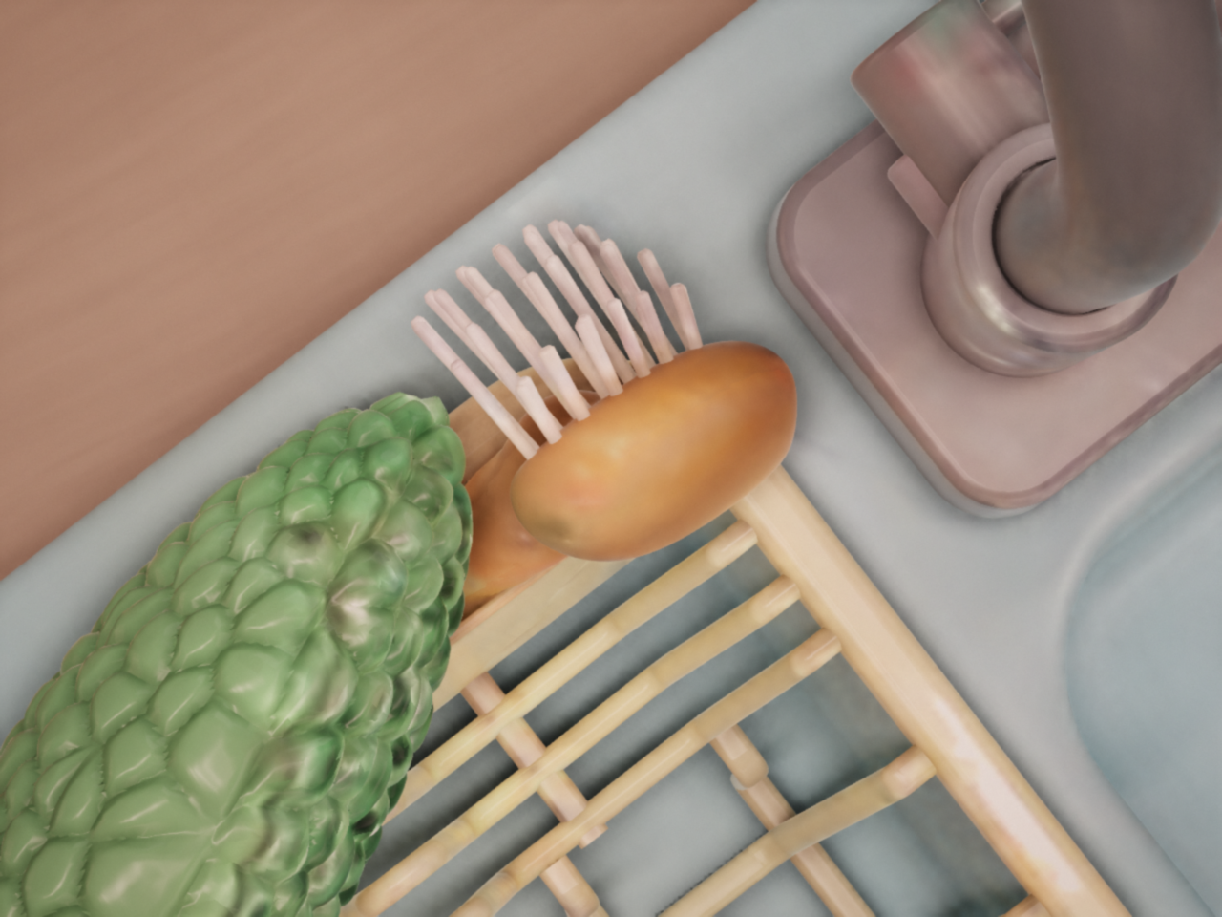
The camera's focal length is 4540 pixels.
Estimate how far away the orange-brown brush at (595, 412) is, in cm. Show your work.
Actual size: about 4.4 cm
Endpoints: (527, 226), (646, 553)
Size in the image = sqrt((646 - 527)^2 + (553 - 226)^2) = 348 px
Depth = focal length * actual size / size in the image = 4540 * 4.4 / 348 = 57.4 cm
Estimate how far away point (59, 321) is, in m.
0.69
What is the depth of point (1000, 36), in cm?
54.4
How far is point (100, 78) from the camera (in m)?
0.70
